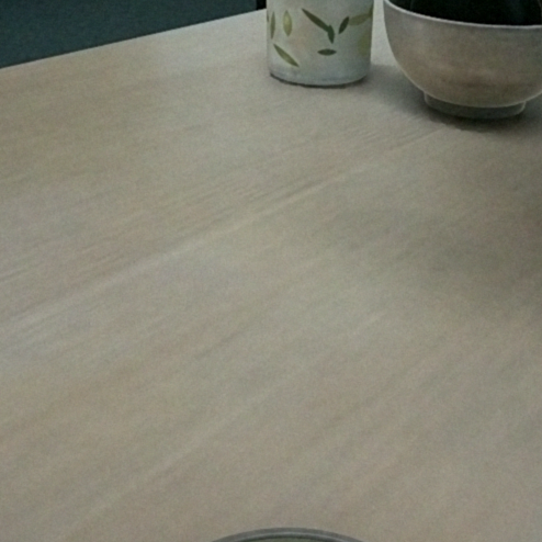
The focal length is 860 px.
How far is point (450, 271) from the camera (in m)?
0.333
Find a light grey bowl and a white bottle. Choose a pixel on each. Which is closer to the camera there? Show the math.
Light grey bowl: pixel (477, 80), depth: about 45.8 cm
White bottle: pixel (336, 36), depth: about 51.7 cm
Compare the depths: 45.8 < 51.7
Closer to the camera: light grey bowl
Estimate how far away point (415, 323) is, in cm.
30.0
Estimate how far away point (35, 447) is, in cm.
23.7
